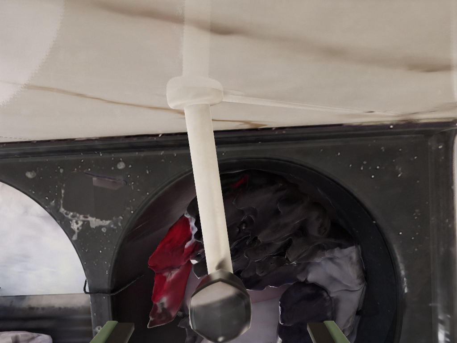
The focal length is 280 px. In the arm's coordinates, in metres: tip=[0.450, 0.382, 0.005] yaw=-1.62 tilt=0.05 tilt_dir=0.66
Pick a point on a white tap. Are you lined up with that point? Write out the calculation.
White tap: pixel (195, 97)
Going straight down, the gripper lands at: (222, 314)
Gap right in the picture: about -0.017 m
Gap up in the picture: about 0.118 m
Picture right, in the arm's axes = (cos(yaw), sin(yaw)) = (cos(-1.62), sin(-1.62)) = (-0.049, -0.999)
Picture up, in the arm's axes = (-sin(yaw), cos(yaw)) = (0.999, -0.049)
Move = gap right * picture right + gap up * picture up = -0.017 * (-0.049, -0.999) + 0.118 * (0.999, -0.049) = (0.119, 0.011) m
Goal = tip + move = (0.450, 0.382) + (0.119, 0.011) = (0.569, 0.393) m
Length of the move = sqrt(0.119^2 + 0.011^2) = 0.120 m
Lined up (within 0.02 m)? 0.120 >= 0.02, so no
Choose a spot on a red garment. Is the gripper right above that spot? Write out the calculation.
Red garment: pixel (174, 277)
Going straight down, the gripper lands at: (222, 314)
Gap right in the picture: about -0.110 m
Gap up in the picture: about -0.134 m (measured in the arm's xy plane; from this camera angle, the point appears above the landing spot)
Picture right, in the arm's axes = (cos(yaw), sin(yaw)) = (cos(-1.62), sin(-1.62)) = (-0.049, -0.999)
Picture up, in the arm's axes = (-sin(yaw), cos(yaw)) = (0.999, -0.049)
Move = gap right * picture right + gap up * picture up = -0.110 * (-0.049, -0.999) + (-0.134) * (0.999, -0.049) = (-0.128, 0.116) m
Goal = tip + move = (0.450, 0.382) + (-0.128, 0.116) = (0.322, 0.498) m
Length of the move = sqrt((-0.128)^2 + 0.116^2) = 0.173 m
Lined up (within 0.02 m)? 0.173 >= 0.02, so no
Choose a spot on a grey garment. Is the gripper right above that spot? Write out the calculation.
Grey garment: pixel (339, 275)
Going straight down, the gripper lands at: (222, 314)
Gap right in the picture: about 0.186 m
Gap up in the picture: about -0.122 m (measured in the arm's xy plane; from this camera angle, the point appears above the landing spot)
Picture right, in the arm's axes = (cos(yaw), sin(yaw)) = (cos(-1.62), sin(-1.62)) = (-0.049, -0.999)
Picture up, in the arm's axes = (-sin(yaw), cos(yaw)) = (0.999, -0.049)
Move = gap right * picture right + gap up * picture up = 0.186 * (-0.049, -0.999) + (-0.122) * (0.999, -0.049) = (-0.131, -0.180) m
Goal = tip + move = (0.450, 0.382) + (-0.131, -0.180) = (0.319, 0.202) m
Length of the move = sqrt((-0.131)^2 + (-0.180)^2) = 0.223 m
Lined up (within 0.02 m)? 0.223 >= 0.02, so no
